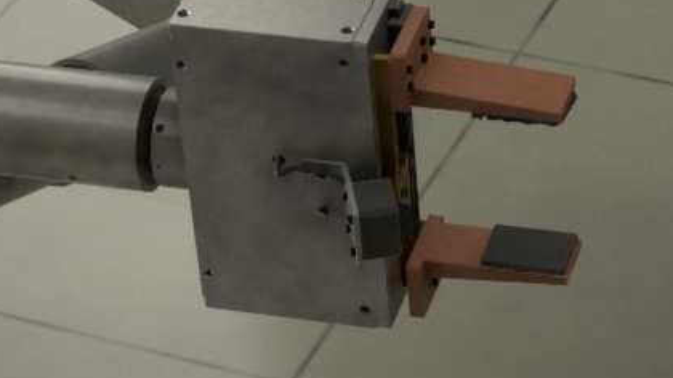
foreground pick, the spot at pixel <580, 362> vs the spot at pixel <215, 213>:
spot at pixel <215, 213>
camera depth of the spot at pixel <630, 39> (feet):
7.3
the spot at pixel <383, 239> distance from viewpoint (feet):
3.9
